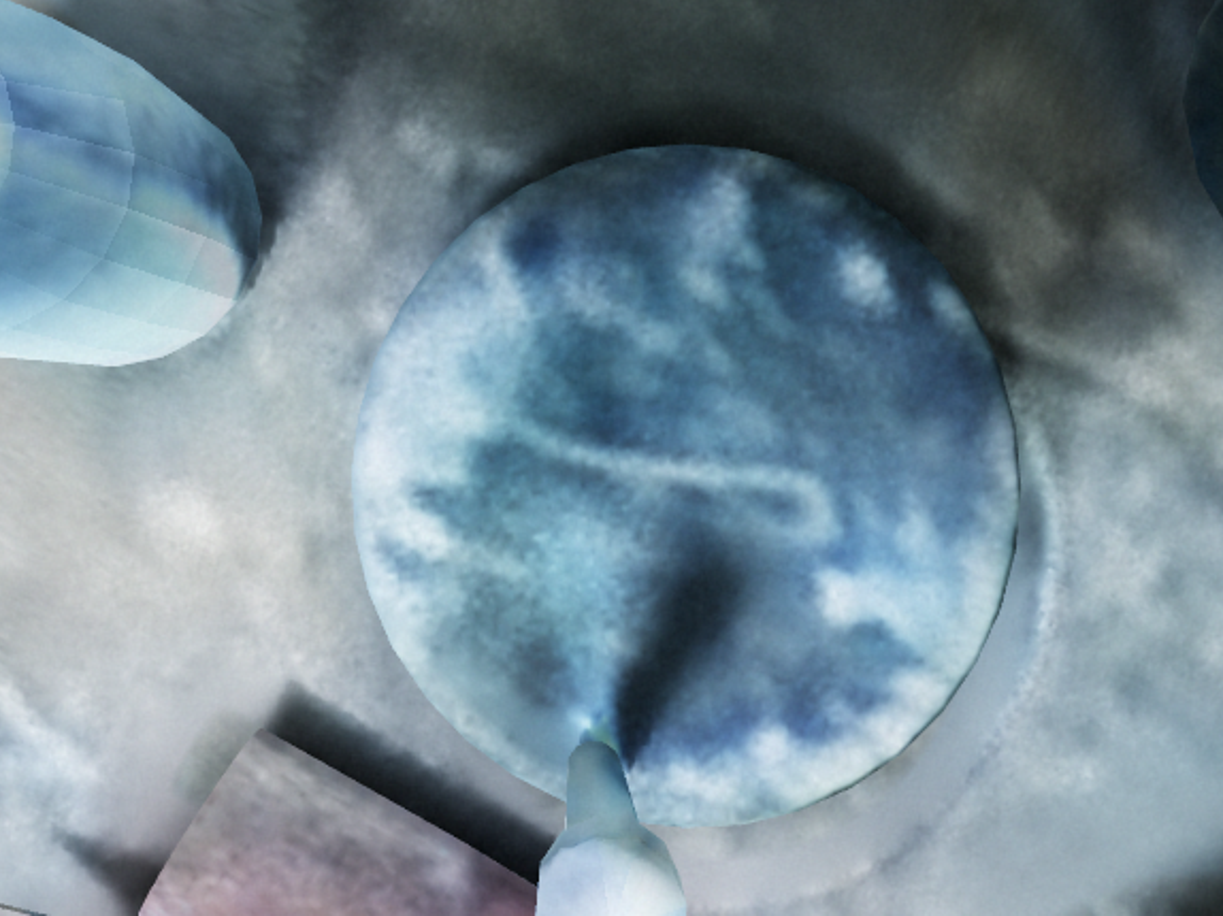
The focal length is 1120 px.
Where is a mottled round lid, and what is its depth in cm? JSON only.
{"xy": [719, 350], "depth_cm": 16.4}
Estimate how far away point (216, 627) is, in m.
0.181
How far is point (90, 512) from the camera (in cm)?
18.2
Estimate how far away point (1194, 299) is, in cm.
17.9
